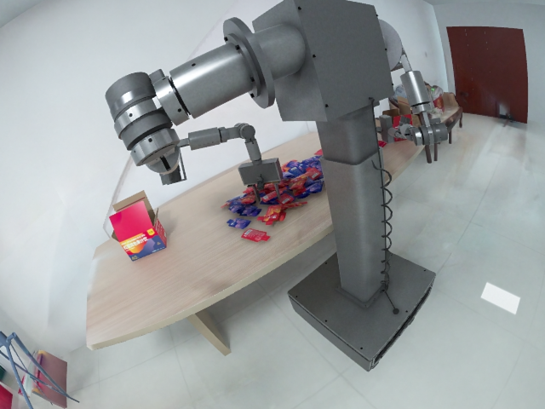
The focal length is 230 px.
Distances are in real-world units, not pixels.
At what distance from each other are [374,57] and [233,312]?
1654 millimetres

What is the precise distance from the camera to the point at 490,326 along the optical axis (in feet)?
2.60

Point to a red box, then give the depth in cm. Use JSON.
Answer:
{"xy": [129, 216], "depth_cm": 101.1}

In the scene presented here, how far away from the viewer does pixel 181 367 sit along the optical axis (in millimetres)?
1202

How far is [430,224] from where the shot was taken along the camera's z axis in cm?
165.8

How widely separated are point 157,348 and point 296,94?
1.82 meters

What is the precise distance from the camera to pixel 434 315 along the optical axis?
1.04 metres

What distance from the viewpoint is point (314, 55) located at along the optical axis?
0.40 metres

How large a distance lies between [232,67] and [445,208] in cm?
216.3

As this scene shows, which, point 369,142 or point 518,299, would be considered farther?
point 518,299

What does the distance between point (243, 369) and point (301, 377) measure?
35.4 cm

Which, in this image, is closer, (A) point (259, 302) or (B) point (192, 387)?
(B) point (192, 387)

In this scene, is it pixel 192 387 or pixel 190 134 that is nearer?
pixel 190 134

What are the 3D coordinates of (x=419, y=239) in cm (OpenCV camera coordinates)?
(115.3, 27.1, 158.0)

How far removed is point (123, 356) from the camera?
1.31 meters

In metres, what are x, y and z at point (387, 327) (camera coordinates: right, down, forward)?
(0.455, 0.485, 0.760)

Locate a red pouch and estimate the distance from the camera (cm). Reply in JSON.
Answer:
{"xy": [273, 210], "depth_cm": 104.4}

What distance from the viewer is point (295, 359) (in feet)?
3.69

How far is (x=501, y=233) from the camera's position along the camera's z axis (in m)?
1.24
